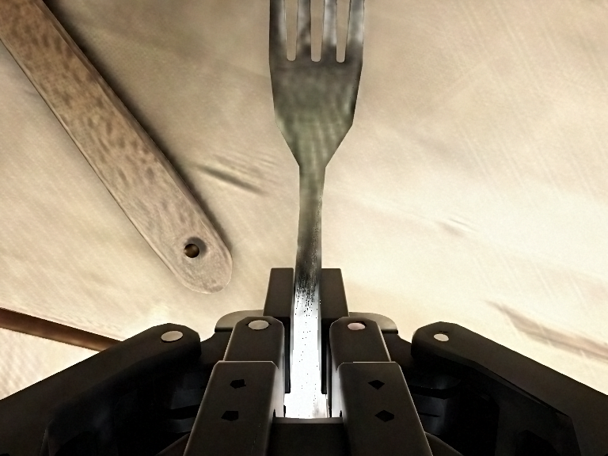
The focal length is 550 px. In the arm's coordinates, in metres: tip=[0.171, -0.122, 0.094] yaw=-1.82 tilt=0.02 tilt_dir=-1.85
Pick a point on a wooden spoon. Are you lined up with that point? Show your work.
Wooden spoon: at (62, 72)
Where the gripper would land: (303, 238)
Error right in the image ≈ -0.089 m
Error up in the image ≈ 0.066 m
Image right, in the arm's axes = (cos(yaw), sin(yaw)) = (cos(-1.82), sin(-1.82)) = (-0.247, -0.969)
Image up, in the arm's axes = (-sin(yaw), cos(yaw)) = (0.969, -0.247)
Move = error right × image right + error up × image up = -0.089 × (-0.247, -0.969) + 0.066 × (0.969, -0.247) = (0.086, 0.070) m
Target = tip + move = (0.171, -0.122) + (0.086, 0.070) = (0.257, -0.052) m
Length of the move = √(0.086² + 0.070²) = 0.111 m
Lined up (within 0.02 m)? 0.111 ≥ 0.02, so no
